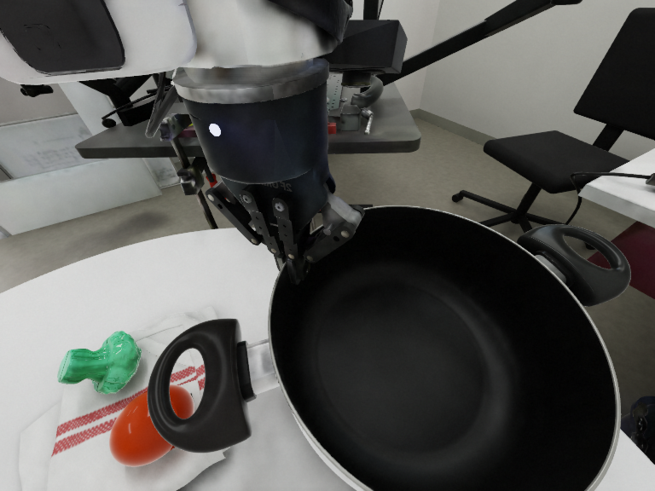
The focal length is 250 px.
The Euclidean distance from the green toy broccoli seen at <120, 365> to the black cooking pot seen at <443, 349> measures 0.322 metres.
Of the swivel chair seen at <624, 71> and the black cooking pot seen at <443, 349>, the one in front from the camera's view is the black cooking pot.
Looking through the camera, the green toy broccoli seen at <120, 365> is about 0.239 metres away.
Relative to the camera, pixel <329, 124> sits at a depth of 0.425 metres.
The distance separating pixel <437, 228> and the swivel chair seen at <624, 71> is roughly 1.538 metres.
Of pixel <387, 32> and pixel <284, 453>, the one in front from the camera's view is pixel <387, 32>.
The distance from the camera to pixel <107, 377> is 0.233 metres.
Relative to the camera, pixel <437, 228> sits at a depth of 0.288 metres.
